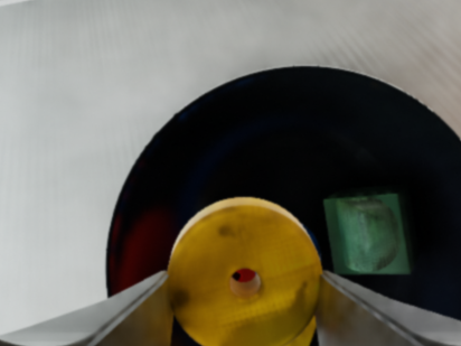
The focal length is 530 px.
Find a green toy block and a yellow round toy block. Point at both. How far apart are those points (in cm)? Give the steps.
Green toy block: pixel (370, 245), depth: about 25.6 cm
Yellow round toy block: pixel (240, 234), depth: about 12.2 cm
Difference in the image plane: about 7.3 cm
Depth difference = 25.6 - 12.2 = 13.4 cm
Distance = sqrt(difference in the image plane^2 + depth difference^2) = sqrt(7.3^2 + 13.4^2) = 15.3 cm
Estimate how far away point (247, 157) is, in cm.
29.1
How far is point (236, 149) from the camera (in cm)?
28.7
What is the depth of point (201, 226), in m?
0.121
